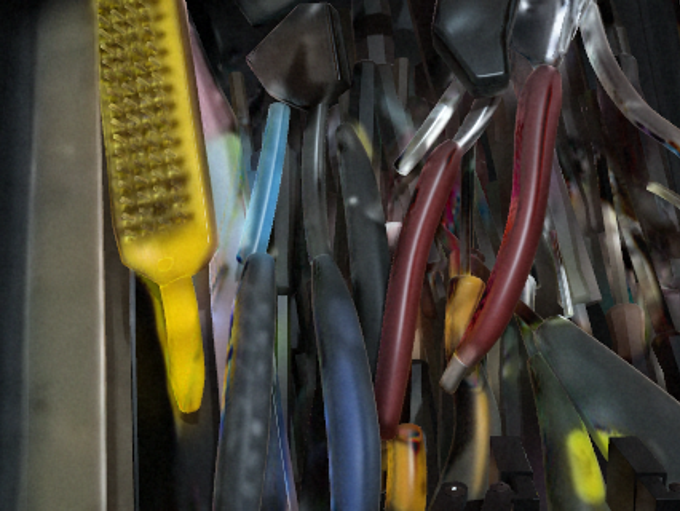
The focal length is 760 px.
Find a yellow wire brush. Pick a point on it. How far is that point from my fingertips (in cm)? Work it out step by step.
Where the fingertips would meet: pixel (564, 473), depth ≈ 19.1 cm
Yellow wire brush: pixel (152, 178), depth ≈ 32.7 cm
Forward = object depth - fingertip depth = 32.7 - 19.1 = 13.6 cm
Right of the fingertips ≈ -14.9 cm
Down from the fingertips ≈ -8.8 cm
Distance = √(forward² + right² + down²) = √(13.6² + (-14.9)² + (-8.8)²) = 22.0 cm
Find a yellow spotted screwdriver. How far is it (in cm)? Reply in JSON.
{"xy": [577, 454], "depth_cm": 24.8}
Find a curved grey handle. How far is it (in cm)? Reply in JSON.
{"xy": [604, 63], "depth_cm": 28.9}
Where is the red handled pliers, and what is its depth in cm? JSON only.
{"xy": [543, 93], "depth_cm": 28.3}
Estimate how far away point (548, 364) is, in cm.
26.9
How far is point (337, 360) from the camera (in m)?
0.26
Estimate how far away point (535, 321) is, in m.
0.28
